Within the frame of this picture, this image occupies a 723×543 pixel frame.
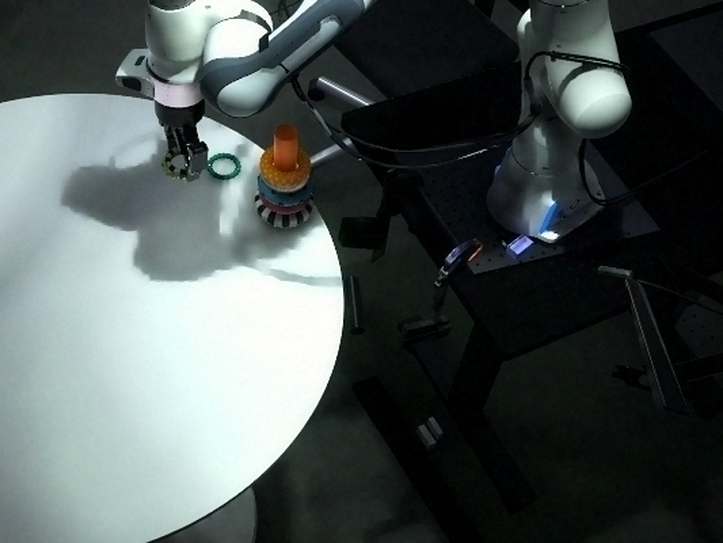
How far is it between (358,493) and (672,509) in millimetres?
830

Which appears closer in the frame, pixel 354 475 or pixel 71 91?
pixel 354 475

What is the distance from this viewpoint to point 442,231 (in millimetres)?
1805

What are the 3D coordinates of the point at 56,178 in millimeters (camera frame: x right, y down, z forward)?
(-539, -164, 1798)

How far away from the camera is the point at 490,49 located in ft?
9.337

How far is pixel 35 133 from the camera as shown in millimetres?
1853

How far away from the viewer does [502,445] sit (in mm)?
2592

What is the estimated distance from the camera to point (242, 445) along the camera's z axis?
5.035 feet

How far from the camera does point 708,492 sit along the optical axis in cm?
268.5

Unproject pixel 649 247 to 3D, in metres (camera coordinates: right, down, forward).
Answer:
(0.526, -0.043, 1.837)

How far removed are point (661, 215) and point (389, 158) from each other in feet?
1.709

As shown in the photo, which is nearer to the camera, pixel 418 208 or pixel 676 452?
pixel 418 208

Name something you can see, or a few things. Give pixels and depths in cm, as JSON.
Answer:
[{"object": "blue ring", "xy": [303, 193], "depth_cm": 174.0}, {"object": "yellow ring", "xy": [270, 170], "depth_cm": 169.8}]

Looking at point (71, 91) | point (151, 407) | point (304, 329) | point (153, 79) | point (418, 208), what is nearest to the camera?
point (153, 79)

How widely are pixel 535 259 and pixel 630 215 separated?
22.4cm

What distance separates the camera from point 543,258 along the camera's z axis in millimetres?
1785

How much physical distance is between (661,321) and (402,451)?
0.816 metres

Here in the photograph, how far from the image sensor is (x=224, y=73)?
132.7 centimetres
